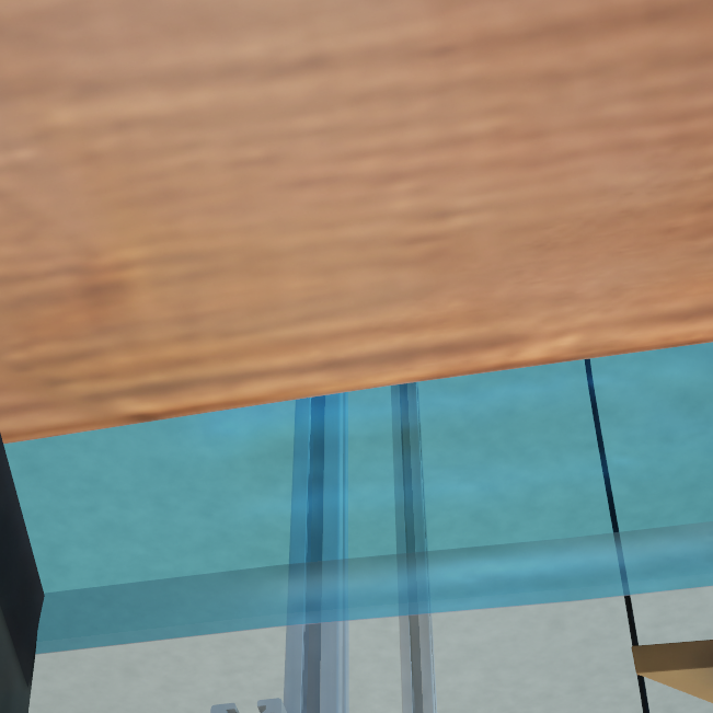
**Question:** Is the spot at pixel (439,163) less than 70mm out from the lens? Reply YES or NO.
**Answer:** NO.

**Question:** Under 400mm from the camera, the spot at pixel (292,217)? Reply YES or NO.
**Answer:** YES.

**Question:** What's the distance from my viewpoint to the spot at pixel (333,673) (millimeters)? Number only.
**Answer:** 434

**Question:** Measure the straight-line distance from the spot at pixel (50,332) to the spot at pixel (18,436). Measure in millimeters. Number only.
**Answer:** 25

